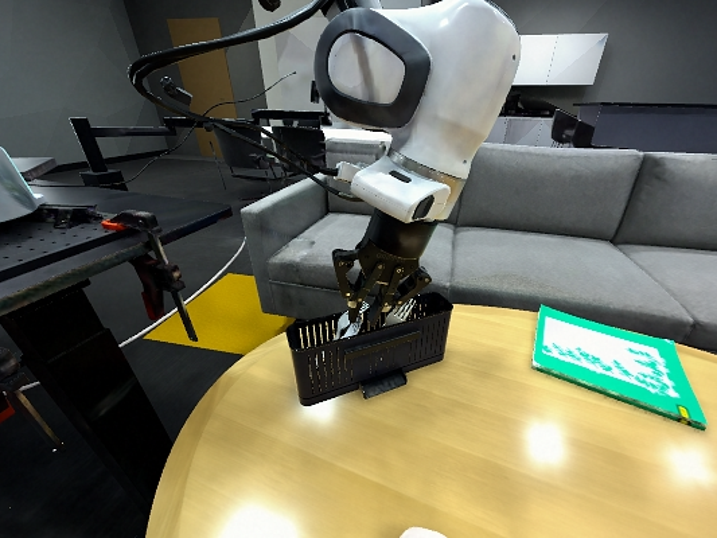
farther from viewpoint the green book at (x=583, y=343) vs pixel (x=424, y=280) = green book at (x=583, y=343)
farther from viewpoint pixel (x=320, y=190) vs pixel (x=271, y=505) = pixel (x=320, y=190)
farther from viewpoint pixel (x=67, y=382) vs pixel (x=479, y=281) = pixel (x=479, y=281)
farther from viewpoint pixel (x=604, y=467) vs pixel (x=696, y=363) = pixel (x=696, y=363)
